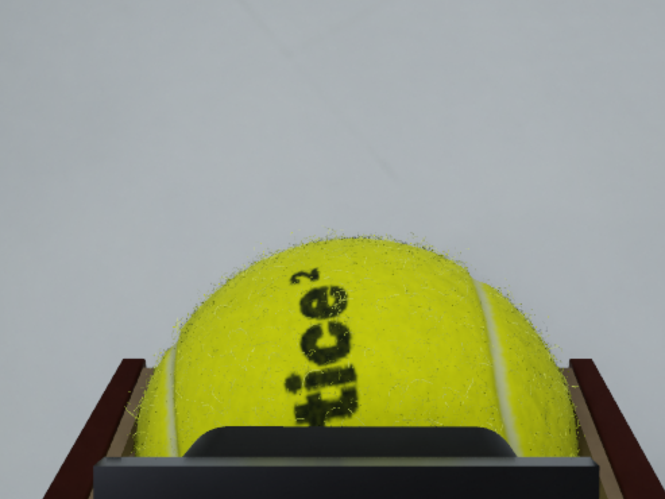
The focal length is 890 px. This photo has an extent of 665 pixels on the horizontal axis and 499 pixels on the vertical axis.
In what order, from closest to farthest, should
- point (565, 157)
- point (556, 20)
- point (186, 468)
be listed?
point (186, 468) → point (565, 157) → point (556, 20)

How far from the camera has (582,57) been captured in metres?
0.295

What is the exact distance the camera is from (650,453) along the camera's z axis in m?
0.223

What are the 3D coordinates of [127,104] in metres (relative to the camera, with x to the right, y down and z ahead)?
(-0.071, -0.050, 0.312)

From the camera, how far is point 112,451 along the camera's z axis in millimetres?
119

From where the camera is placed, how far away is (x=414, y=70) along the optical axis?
302 millimetres

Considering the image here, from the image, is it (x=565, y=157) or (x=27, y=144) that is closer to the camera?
(x=565, y=157)

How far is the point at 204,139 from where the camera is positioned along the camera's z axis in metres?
0.299

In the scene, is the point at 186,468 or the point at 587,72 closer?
the point at 186,468

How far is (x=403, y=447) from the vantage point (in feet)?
0.189

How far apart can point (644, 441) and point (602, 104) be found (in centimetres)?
11.3

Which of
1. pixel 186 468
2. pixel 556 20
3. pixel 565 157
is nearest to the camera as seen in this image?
pixel 186 468

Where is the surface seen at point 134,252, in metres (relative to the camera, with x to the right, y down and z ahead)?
(-0.062, 0.001, 0.279)

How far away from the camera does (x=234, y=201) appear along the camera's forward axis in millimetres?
284

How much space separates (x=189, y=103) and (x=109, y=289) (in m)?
0.074

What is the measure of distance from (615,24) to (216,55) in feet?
0.458

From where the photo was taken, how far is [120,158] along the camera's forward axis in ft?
0.982

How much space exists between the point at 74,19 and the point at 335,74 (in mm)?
106

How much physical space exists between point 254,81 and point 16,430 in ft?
0.453

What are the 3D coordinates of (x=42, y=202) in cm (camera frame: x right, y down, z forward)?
(-9.5, -1.5, 29.4)

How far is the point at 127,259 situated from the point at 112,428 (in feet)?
0.525

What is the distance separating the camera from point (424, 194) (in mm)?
275
